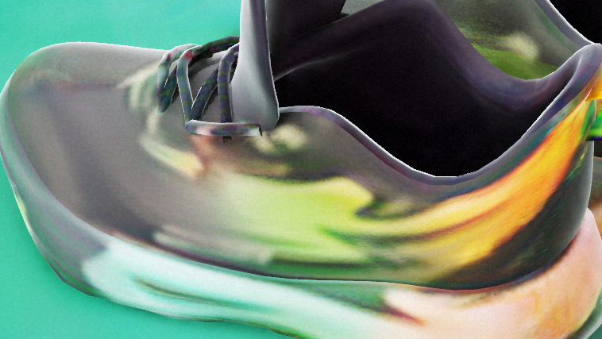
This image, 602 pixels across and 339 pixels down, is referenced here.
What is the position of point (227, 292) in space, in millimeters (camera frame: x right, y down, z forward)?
(-25, 42, 409)

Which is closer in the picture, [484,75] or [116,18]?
[484,75]

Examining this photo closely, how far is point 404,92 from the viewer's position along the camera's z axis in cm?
41.9

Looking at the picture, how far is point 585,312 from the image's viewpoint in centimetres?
37.7

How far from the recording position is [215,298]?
1.354ft

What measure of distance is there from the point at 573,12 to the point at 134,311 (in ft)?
0.700

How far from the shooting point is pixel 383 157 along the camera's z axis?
1.143 feet

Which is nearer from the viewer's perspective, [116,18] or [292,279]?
[292,279]

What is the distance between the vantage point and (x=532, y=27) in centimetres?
39.8

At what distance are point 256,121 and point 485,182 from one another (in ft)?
0.244

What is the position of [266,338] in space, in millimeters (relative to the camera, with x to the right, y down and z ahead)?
(-12, 60, 420)

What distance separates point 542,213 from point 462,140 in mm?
73

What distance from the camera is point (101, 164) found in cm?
42.1

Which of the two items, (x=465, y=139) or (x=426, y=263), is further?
(x=465, y=139)

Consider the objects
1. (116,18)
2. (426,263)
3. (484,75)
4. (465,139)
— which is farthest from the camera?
(116,18)

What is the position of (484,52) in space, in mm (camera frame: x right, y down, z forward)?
(65, -41, 419)

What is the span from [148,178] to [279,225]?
54 millimetres

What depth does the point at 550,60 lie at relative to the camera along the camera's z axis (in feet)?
1.314

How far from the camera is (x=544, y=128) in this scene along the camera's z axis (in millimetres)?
328

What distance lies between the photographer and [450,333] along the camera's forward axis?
37.5cm

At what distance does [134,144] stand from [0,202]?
0.309 ft

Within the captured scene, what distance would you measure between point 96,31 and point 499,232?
0.908 feet

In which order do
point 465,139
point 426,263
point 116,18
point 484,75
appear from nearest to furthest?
point 426,263 → point 484,75 → point 465,139 → point 116,18
